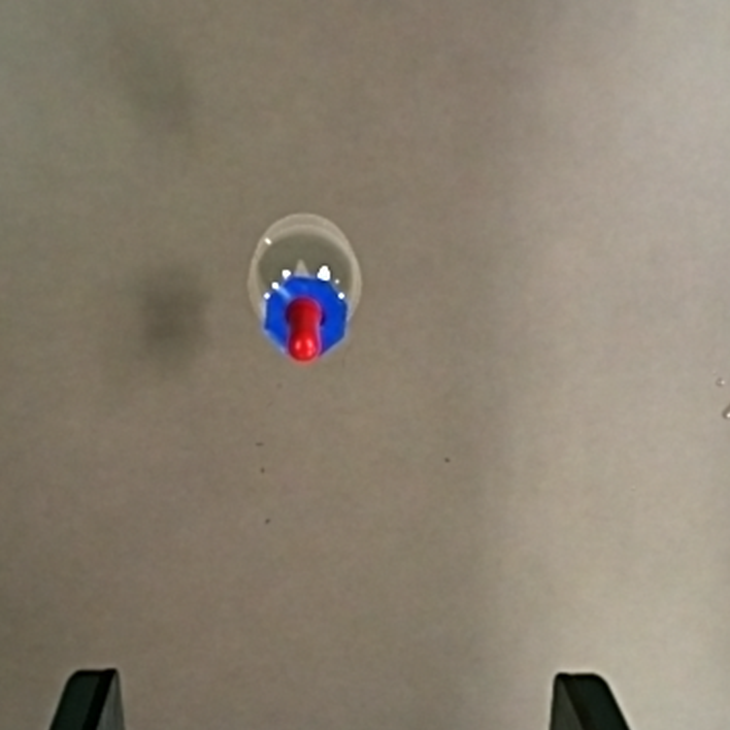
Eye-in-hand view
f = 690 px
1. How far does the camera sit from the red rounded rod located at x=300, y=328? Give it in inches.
The depth of the red rounded rod located at x=300, y=328 is 10 in.
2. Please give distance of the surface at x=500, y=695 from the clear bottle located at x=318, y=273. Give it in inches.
The straight-line distance between the surface at x=500, y=695 and the clear bottle located at x=318, y=273 is 14 in.
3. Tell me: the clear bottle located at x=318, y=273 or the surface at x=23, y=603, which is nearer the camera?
Of the surface at x=23, y=603 and the clear bottle located at x=318, y=273, the one nearer the lens is the clear bottle located at x=318, y=273.
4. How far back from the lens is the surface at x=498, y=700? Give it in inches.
The distance between the lens and the surface at x=498, y=700 is 21 in.
